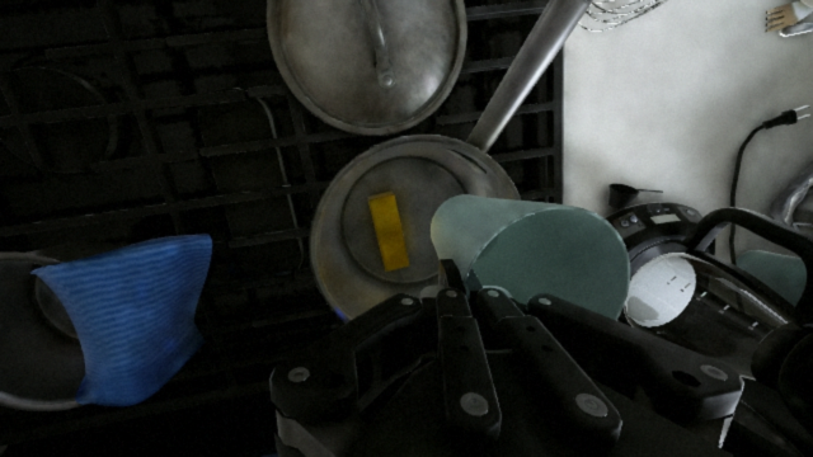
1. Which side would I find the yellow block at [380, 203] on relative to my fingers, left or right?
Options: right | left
left
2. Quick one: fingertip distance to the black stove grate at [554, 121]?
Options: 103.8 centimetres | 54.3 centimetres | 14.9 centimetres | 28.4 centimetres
28.4 centimetres
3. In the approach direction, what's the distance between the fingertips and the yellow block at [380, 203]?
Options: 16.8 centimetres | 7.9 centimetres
16.8 centimetres
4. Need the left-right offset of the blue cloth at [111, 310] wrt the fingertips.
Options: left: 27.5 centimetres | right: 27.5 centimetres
left: 27.5 centimetres
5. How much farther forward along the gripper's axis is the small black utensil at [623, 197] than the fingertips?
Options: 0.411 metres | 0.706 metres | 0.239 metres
0.239 metres
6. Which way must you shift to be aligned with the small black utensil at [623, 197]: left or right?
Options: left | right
right
